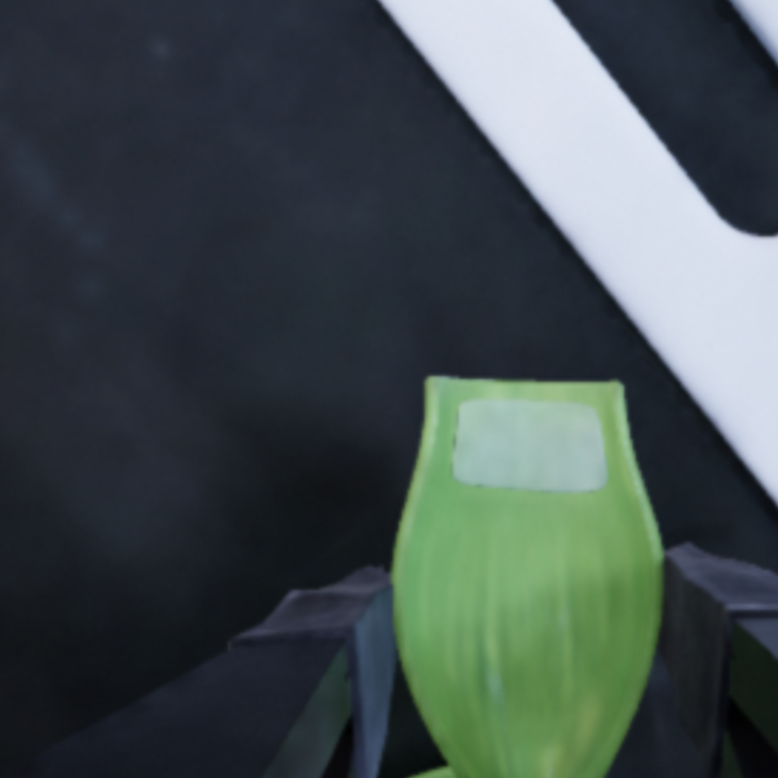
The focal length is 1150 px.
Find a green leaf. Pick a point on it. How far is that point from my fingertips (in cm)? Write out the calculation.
Where the fingertips would meet: pixel (527, 572), depth ≈ 14.9 cm
Green leaf: pixel (559, 651), depth ≈ 15.0 cm
Ahead = object depth - fingertip depth = 15.0 - 14.9 = 0.1 cm
Right of the fingertips ≈ 0.4 cm
Down from the fingertips ≈ 1.0 cm
Straight-line distance = sqrt(ahead^2 + right^2 + down^2) = sqrt(0.1^2 + 0.4^2 + 1.0^2) = 1.1 cm
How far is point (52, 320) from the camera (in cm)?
19.3
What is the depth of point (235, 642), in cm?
11.8
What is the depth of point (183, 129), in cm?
18.8
